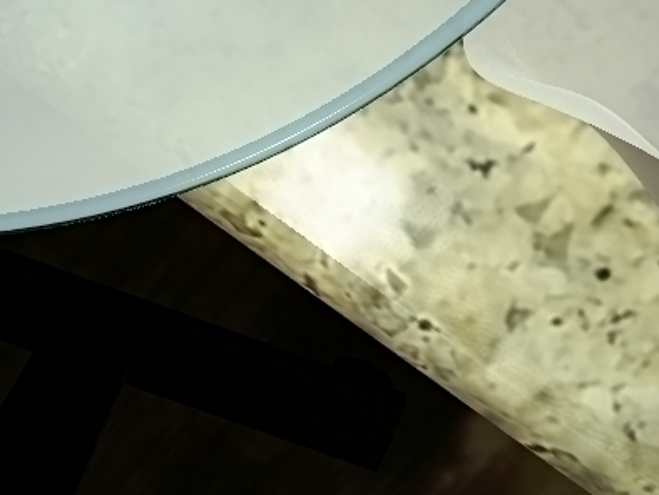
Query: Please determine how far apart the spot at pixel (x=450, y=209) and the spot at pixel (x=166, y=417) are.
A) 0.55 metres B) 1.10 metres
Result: B
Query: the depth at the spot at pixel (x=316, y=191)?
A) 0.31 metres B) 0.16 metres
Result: A
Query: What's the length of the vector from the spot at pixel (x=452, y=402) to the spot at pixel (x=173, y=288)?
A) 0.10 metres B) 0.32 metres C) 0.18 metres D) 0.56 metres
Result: B
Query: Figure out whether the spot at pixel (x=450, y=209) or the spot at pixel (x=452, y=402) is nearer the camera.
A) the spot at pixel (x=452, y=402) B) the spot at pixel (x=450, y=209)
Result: B
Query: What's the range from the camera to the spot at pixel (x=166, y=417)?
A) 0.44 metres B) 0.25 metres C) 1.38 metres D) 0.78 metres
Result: C
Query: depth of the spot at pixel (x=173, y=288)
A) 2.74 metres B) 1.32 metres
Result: B
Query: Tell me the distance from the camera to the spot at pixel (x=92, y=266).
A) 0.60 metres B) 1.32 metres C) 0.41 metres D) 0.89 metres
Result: B
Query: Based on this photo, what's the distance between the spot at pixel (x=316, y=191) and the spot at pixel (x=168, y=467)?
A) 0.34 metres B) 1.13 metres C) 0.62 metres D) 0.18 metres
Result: B
